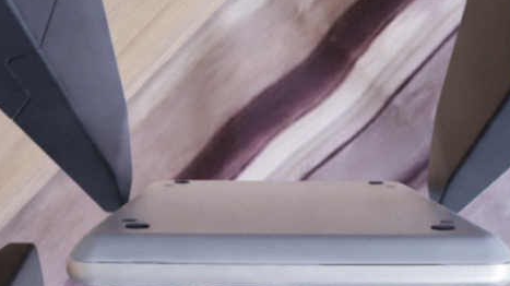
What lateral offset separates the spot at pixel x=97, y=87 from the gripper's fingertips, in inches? 1.3 in to the left
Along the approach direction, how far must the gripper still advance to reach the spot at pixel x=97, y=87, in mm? 27 mm
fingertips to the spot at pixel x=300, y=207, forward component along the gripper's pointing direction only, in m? 0.010 m
